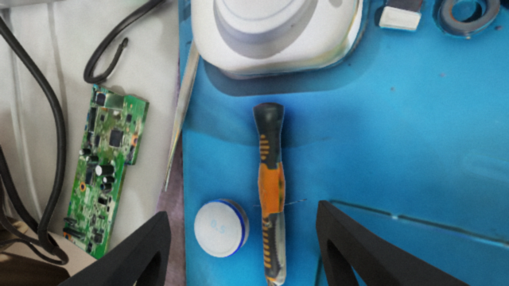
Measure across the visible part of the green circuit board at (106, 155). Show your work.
Real size ≈ 13.9 cm
Edge pixels: (84, 251), (120, 95)
Apparent size = √((120 - 84)² + (251 - 95)²) = 160 px
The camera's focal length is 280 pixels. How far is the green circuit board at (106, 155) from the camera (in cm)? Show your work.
Distance from the camera = focal length · real size / apparent size = 280 · 13.9 / 160 = 24.3 cm
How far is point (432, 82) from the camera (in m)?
0.134
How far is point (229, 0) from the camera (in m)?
0.152
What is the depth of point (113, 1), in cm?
23.4
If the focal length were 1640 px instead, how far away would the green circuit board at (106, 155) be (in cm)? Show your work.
Distance from the camera = focal length · real size / apparent size = 1640 · 13.9 / 160 = 142.5 cm
